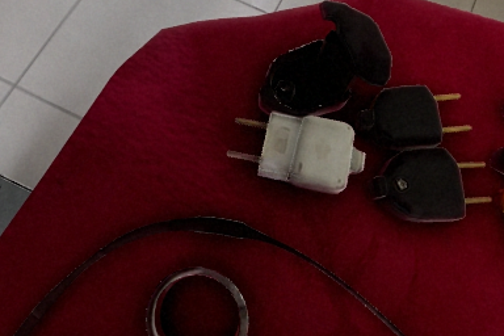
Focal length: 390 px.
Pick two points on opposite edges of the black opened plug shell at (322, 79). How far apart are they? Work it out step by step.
Physical span ≈ 6.1 cm
Edge pixels: (292, 117), (372, 19)
Span in the image = sqrt((372 - 292)^2 + (117 - 19)^2) = 127 px
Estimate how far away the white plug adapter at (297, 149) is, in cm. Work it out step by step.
Physical span ≈ 3.5 cm
Edge pixels: (290, 183), (305, 116)
Span in the image = sqrt((305 - 290)^2 + (183 - 116)^2) = 69 px
Depth = focal length * physical span / span in the image = 390 * 3.5 / 69 = 19.8 cm
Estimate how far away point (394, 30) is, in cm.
24.0
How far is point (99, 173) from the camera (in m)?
0.20
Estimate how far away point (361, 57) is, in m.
0.18
